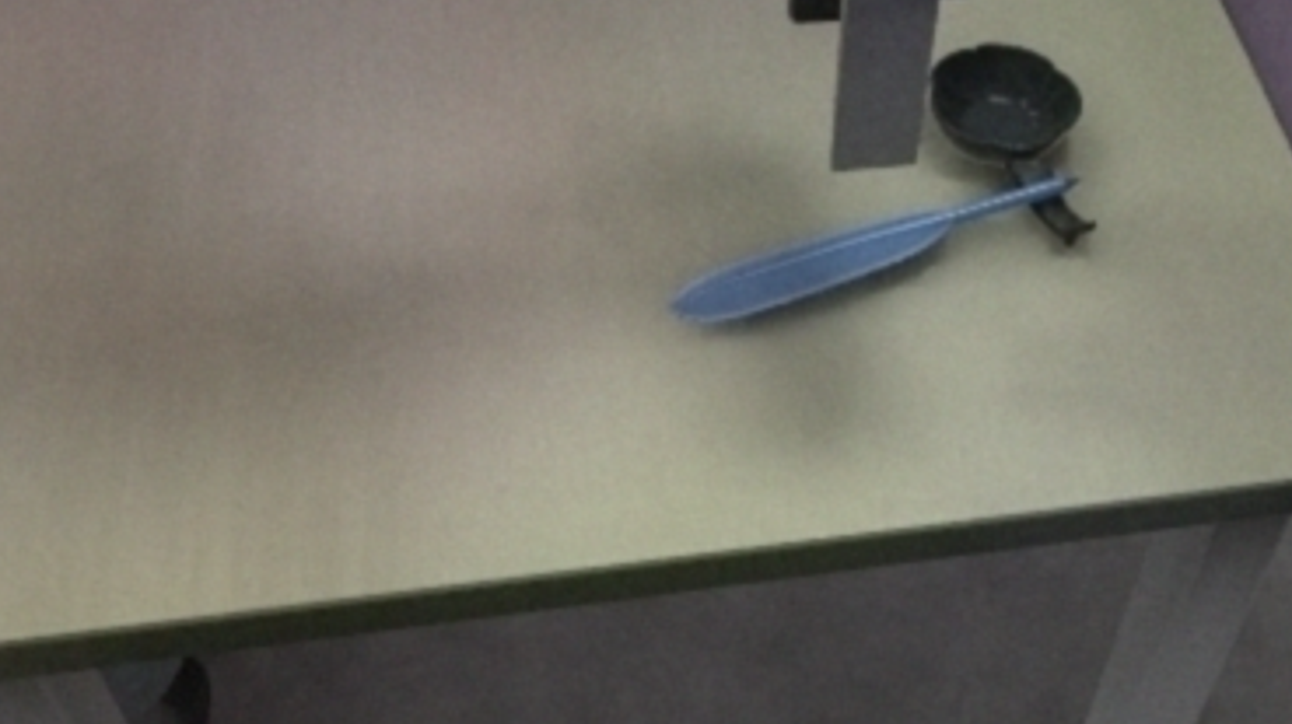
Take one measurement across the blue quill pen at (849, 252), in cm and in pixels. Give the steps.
Actual size ≈ 17.7 cm
Edges: (672, 312), (1074, 178)
Size in pixels = √((1074 − 672)² + (312 − 178)²) = 424 px
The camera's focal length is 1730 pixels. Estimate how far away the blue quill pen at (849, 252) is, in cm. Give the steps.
Distance from the camera = focal length × actual size ÷ size in pixels = 1730 × 17.7 ÷ 424 = 72.2 cm
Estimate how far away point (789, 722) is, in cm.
141.6
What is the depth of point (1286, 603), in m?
1.528
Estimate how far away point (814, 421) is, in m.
0.657
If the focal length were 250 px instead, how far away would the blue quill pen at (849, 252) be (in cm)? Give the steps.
Distance from the camera = focal length × actual size ÷ size in pixels = 250 × 17.7 ÷ 424 = 10.4 cm
